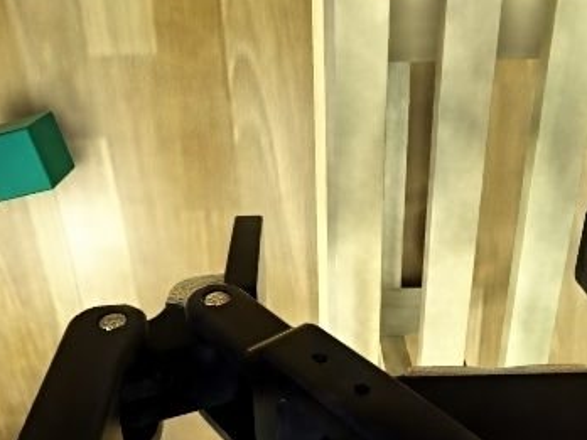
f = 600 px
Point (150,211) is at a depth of 11 inches.
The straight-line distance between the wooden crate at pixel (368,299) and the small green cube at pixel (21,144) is 6 inches.
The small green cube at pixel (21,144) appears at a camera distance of 9 inches.
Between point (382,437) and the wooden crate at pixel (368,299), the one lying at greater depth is the wooden crate at pixel (368,299).
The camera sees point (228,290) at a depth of 4 inches.
